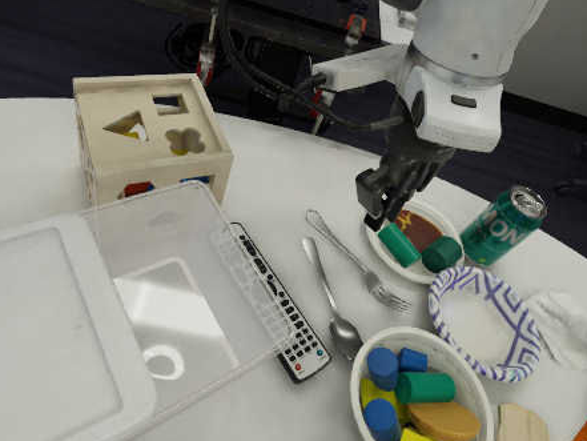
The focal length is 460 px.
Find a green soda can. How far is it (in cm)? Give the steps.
Location: (502, 219)
Endpoints: (470, 259), (536, 193)
Apparent size = √((536 − 470)² + (259 − 193)²) = 93 px
Actual size ≈ 12.9 cm
Depth = focal length × actual size / apparent size = 460 × 12.9 / 93 = 63.8 cm
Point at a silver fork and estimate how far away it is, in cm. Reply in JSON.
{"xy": [318, 225], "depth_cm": 63.9}
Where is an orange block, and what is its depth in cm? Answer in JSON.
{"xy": [447, 429], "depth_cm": 43.4}
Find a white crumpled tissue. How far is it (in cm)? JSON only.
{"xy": [581, 329], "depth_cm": 61.6}
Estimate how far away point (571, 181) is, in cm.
206.9
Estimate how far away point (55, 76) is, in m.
1.74
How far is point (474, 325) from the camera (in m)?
0.60
